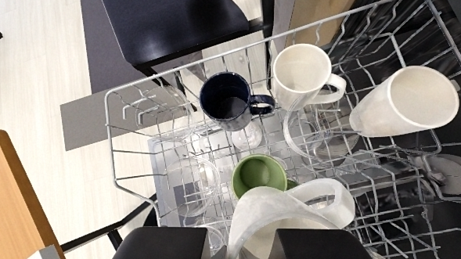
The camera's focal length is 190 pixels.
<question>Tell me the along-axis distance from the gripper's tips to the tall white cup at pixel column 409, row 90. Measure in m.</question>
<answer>0.193 m ahead.</answer>
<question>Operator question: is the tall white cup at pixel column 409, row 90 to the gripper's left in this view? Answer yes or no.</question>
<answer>No.</answer>
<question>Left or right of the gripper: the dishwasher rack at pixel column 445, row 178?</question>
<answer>That's right.</answer>
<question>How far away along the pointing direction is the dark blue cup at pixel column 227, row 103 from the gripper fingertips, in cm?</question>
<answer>Looks like 29.7 cm.</answer>
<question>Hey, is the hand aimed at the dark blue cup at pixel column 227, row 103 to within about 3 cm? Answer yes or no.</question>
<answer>No.</answer>
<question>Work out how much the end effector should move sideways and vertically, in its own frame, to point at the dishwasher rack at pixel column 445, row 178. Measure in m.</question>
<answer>The gripper should go 0.329 m right and 0.035 m down.</answer>
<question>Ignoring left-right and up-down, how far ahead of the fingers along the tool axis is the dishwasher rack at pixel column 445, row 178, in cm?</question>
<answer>Close to 14.8 cm.</answer>
